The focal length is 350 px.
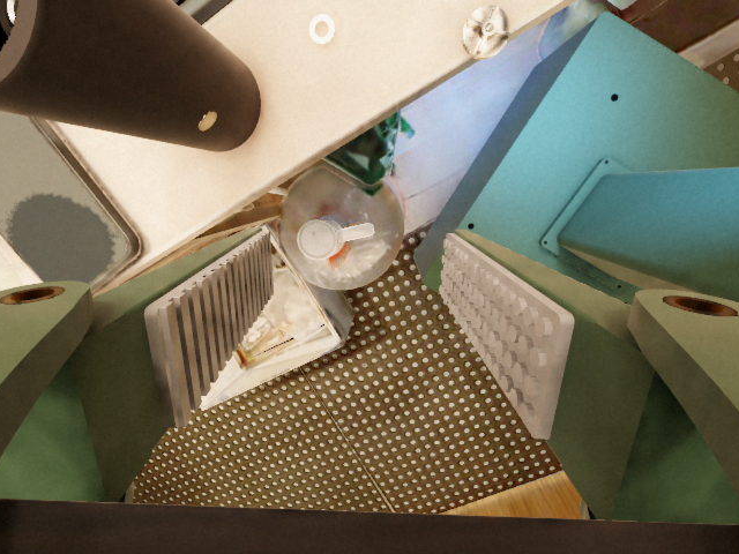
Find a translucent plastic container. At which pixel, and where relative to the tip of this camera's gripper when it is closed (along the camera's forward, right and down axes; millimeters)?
[326, 216], offset (502, -75, -102)

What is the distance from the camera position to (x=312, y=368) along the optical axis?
1.143m

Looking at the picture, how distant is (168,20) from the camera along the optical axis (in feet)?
0.347

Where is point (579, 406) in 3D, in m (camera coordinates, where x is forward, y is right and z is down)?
(0.051, 0.028, 0.018)

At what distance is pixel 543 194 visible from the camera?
0.675m

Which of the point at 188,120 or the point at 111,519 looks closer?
the point at 111,519

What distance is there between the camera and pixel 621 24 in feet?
1.984

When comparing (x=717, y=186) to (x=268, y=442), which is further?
(x=268, y=442)

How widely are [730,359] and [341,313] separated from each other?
926 millimetres

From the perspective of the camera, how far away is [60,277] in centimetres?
20.9

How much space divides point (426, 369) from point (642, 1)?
1.027 metres

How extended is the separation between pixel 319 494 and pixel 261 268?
142.3 cm

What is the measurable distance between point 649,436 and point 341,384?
1.170 meters

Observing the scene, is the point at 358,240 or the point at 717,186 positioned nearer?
the point at 717,186

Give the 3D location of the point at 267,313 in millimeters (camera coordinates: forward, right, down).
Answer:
(1036, -312, 110)

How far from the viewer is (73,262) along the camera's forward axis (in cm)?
20.6

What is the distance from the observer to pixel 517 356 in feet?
0.213

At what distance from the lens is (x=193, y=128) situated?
5.53 inches
